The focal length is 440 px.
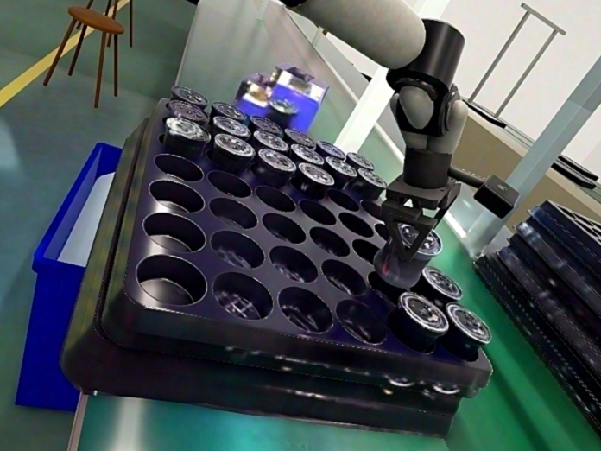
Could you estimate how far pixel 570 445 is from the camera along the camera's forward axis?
712 mm

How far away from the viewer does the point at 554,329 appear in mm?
915

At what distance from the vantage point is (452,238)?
4.180 ft

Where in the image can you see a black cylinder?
(421,322)

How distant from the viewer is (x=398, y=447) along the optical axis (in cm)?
54.5

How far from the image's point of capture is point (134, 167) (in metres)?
0.70

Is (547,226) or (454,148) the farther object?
(547,226)

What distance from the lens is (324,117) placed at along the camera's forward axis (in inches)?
69.41

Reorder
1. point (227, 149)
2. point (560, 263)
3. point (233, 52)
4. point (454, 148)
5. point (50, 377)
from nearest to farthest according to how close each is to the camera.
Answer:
1. point (454, 148)
2. point (227, 149)
3. point (560, 263)
4. point (50, 377)
5. point (233, 52)

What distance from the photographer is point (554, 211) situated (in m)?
1.00

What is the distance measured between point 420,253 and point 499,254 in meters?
0.67

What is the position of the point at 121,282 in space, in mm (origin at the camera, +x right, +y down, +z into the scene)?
(-174, 56, 424)

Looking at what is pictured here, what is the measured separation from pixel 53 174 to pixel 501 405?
1.94 meters

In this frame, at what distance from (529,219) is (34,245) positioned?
1.58m

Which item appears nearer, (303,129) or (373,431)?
(373,431)

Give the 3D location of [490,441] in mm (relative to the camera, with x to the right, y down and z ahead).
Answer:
(282, 319, 636)

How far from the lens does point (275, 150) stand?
2.630 feet

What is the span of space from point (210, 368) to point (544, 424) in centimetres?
60.3
